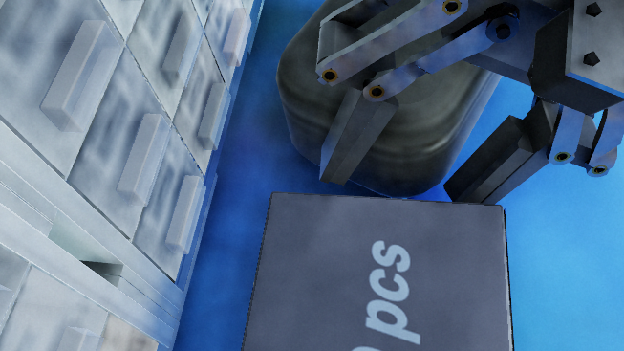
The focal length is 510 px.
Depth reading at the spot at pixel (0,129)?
14.3 cm.
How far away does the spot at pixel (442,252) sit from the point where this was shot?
22.1 cm.
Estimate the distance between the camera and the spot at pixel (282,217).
23.9 cm.
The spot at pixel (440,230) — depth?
22.6 cm.
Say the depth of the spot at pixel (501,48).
18.1 cm.
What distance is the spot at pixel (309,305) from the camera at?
21.6 cm.
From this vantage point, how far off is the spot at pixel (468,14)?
17.2 cm.
